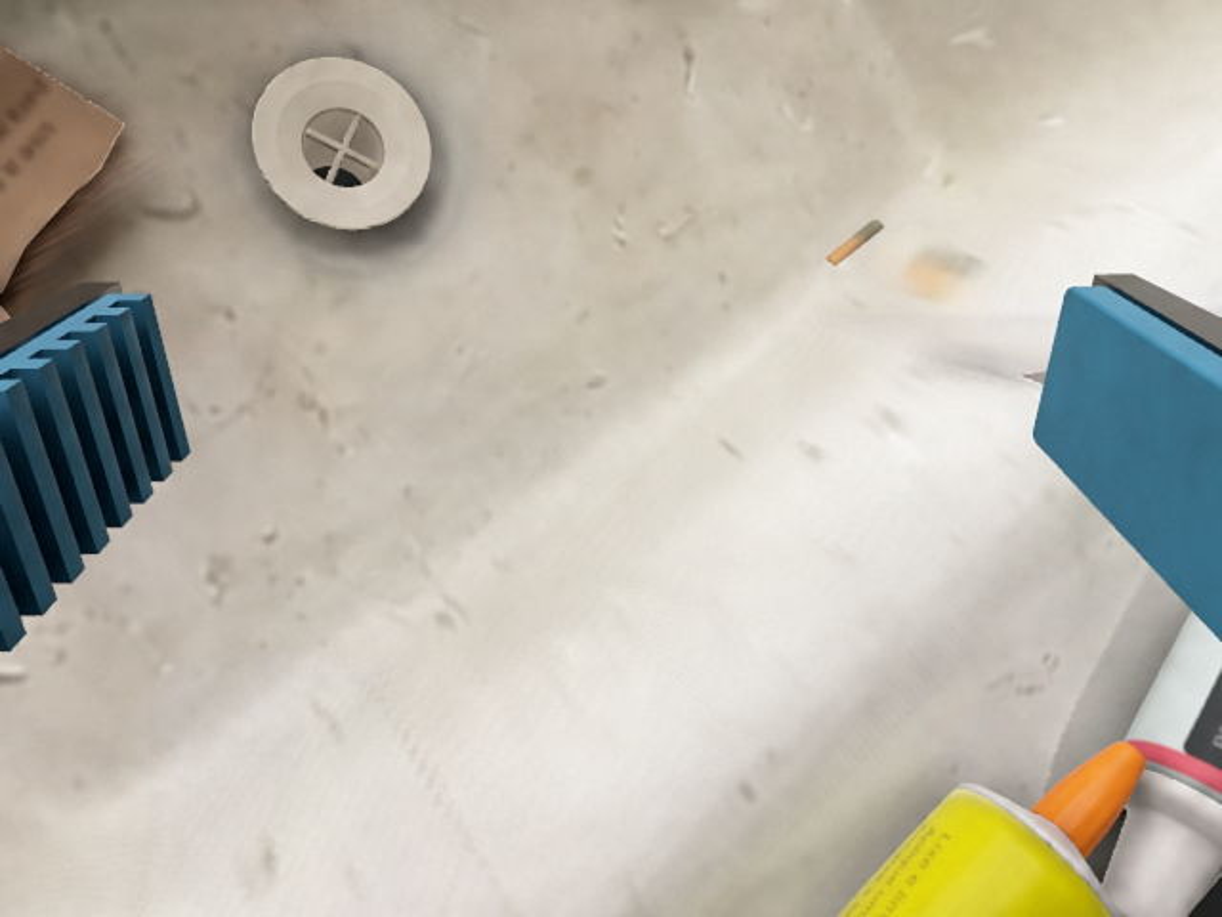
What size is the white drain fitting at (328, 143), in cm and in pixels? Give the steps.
True size: about 5.1 cm
Endpoints: (252, 143), (429, 143)
Size in the image = 429 - 252 = 177 px
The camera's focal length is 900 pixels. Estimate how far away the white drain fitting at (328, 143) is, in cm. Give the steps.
Distance = focal length * true size / size in the image = 900 * 5.1 / 177 = 25.9 cm
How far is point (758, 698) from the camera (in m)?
0.192
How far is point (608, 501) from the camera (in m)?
0.272
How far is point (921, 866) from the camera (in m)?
0.162
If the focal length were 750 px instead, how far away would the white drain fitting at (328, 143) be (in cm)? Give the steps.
Distance = focal length * true size / size in the image = 750 * 5.1 / 177 = 21.6 cm
